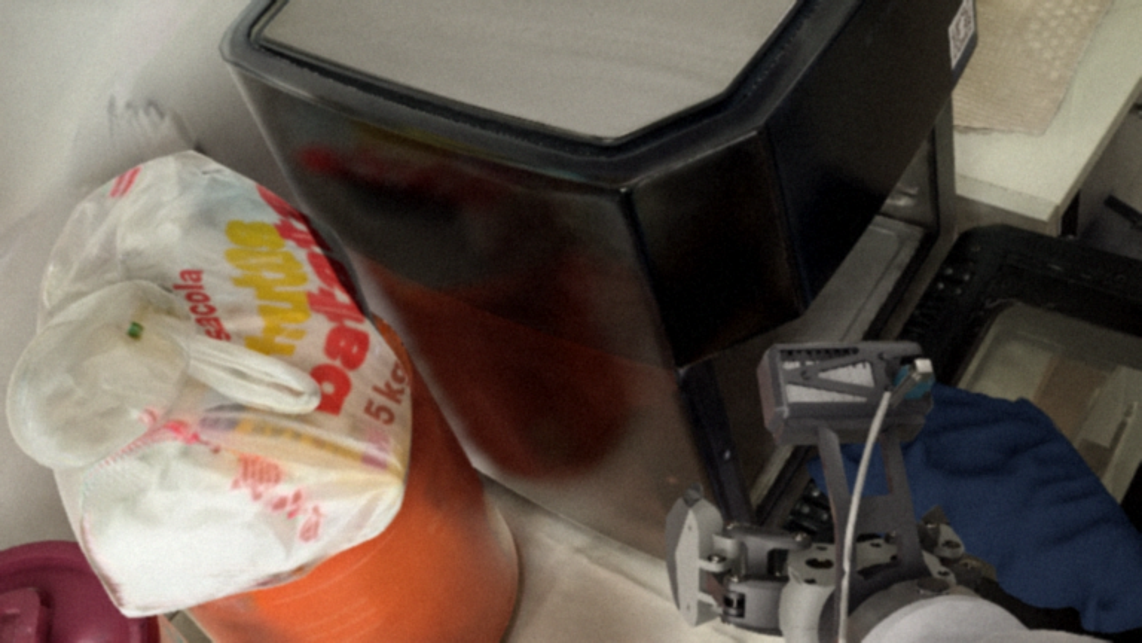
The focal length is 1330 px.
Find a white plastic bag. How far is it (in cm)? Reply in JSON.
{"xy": [185, 490], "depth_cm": 66.0}
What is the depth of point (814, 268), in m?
0.660
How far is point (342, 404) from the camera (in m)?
0.694
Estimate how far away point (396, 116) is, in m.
0.638
